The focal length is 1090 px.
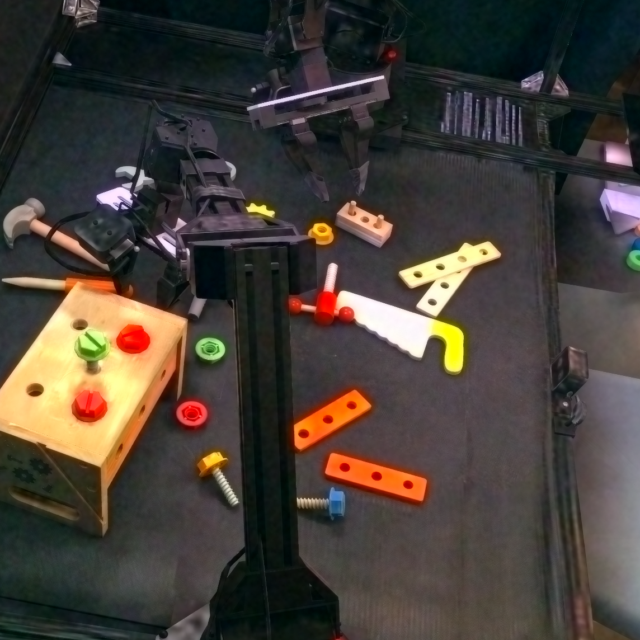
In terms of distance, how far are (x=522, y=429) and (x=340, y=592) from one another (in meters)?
0.32

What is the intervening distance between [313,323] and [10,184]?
445mm

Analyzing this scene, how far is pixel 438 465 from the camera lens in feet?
3.98

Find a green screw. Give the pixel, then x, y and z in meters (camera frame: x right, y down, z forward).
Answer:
[94,349], at (-0.215, 0.028, 1.032)

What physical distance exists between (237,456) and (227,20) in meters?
0.85

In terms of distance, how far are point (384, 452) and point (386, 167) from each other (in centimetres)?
50.6

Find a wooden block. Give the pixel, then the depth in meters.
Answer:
(353,221), 1.440 meters

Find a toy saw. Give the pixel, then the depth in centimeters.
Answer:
[389, 324], 134.1 centimeters

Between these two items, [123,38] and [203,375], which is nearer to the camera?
[203,375]

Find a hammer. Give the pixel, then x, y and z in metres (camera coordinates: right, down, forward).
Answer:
[19,222], at (-0.372, -0.121, 1.344)

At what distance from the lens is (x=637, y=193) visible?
76.12 inches

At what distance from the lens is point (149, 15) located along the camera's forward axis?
1.71 meters

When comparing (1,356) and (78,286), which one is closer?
(78,286)

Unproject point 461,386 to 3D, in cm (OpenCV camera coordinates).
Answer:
(16.9, 8.0, 129.8)

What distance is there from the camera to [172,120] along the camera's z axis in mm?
1081

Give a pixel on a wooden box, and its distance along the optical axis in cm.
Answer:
(17, 433), 100.8 cm

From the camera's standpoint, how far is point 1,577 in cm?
104.5

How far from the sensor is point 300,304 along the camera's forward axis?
1.33 m

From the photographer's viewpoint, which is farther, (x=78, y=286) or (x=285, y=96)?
(x=285, y=96)

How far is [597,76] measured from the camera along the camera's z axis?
174.9cm

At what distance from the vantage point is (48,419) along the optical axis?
3.358 ft

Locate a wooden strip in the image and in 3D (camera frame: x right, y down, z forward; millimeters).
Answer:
[473,258], at (203, -82, 1441)

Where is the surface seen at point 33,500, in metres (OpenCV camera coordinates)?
(-0.289, 0.182, 1.091)
